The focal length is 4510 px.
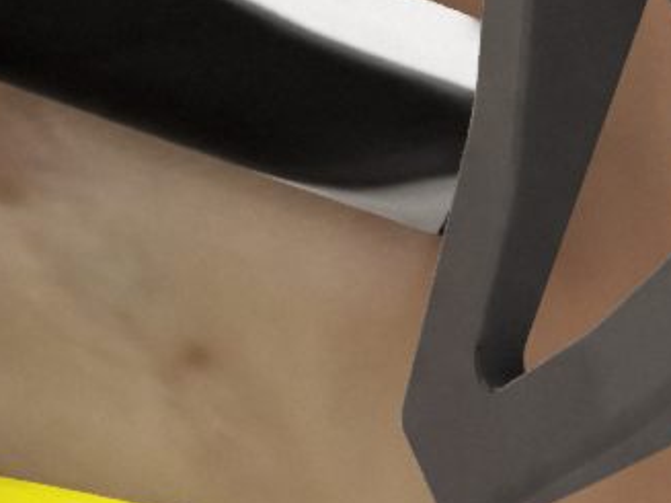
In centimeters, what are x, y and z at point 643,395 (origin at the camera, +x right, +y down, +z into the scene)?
(2.6, 1.2, 38.0)

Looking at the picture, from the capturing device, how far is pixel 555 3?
1.283 ft

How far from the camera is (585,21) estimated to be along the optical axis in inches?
15.51

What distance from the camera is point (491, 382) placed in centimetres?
40.6

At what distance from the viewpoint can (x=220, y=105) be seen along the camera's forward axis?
0.506 meters

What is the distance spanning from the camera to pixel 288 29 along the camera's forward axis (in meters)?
0.504

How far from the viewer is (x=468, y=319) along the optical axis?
1.334 feet

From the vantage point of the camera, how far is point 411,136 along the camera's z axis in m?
0.506

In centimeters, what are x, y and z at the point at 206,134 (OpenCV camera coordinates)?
(-1.5, -1.3, 51.0)

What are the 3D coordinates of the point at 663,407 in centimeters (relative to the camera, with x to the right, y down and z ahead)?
(2.8, 1.3, 38.0)

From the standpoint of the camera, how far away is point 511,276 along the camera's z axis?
1.327 ft

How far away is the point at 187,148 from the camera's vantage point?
0.516 m
